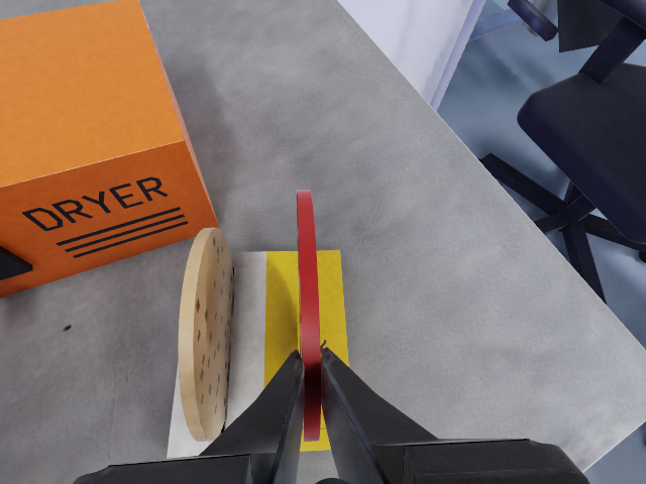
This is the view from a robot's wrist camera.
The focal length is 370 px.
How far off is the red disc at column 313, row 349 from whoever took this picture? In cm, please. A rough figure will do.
12 cm
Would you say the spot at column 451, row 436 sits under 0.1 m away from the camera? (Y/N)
N
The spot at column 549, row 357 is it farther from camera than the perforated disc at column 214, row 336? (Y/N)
Y
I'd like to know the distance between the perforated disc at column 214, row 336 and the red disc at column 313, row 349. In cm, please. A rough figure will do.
9 cm
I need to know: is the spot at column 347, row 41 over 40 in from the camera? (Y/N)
N
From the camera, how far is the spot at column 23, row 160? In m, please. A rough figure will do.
0.19 m
